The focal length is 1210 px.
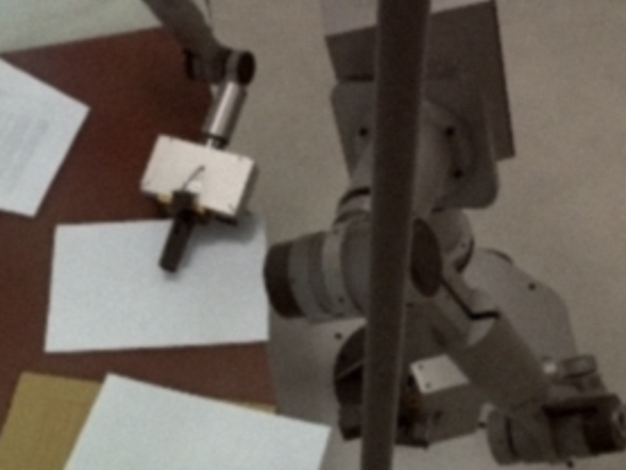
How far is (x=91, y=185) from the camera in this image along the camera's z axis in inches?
68.69

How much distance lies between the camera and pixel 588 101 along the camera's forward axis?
9.290 feet

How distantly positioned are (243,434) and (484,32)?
1.883 feet

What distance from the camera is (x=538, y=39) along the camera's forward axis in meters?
2.956

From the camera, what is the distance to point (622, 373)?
2.395 meters

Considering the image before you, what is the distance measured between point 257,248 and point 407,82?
1.167m

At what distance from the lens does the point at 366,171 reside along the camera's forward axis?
1.136 meters

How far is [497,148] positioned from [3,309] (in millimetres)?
702

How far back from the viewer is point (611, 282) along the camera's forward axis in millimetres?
2525

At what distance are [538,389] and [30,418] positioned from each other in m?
0.665

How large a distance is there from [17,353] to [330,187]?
1.225 meters

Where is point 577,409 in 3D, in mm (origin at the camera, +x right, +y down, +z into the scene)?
(261, 173, 1216)

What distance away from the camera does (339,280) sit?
104.7 centimetres

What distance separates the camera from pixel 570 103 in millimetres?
2829

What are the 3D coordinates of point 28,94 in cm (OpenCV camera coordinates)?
(-44.2, -21.9, 185.5)

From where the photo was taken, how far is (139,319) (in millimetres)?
1600

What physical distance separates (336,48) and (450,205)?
0.651ft

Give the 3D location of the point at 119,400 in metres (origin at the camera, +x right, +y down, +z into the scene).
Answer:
(-0.245, 0.209, 1.511)
